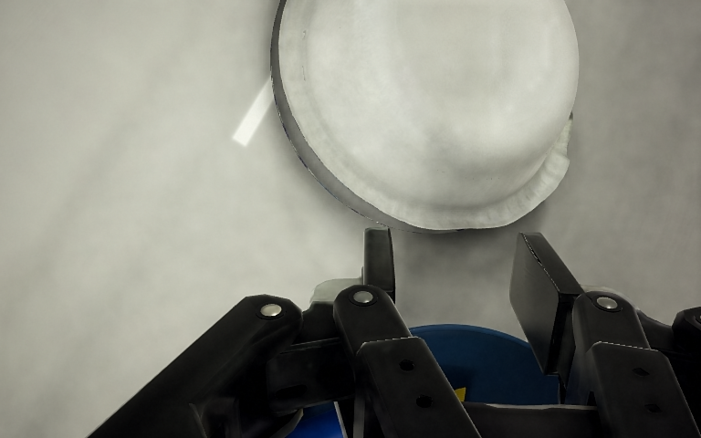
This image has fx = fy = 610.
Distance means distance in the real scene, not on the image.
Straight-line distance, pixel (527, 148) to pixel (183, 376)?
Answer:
181 millimetres
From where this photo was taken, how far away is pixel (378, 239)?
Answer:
158 millimetres
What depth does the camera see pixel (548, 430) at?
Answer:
95 millimetres
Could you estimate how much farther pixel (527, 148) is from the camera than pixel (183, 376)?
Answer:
142 millimetres
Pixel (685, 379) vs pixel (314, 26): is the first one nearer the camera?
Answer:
yes
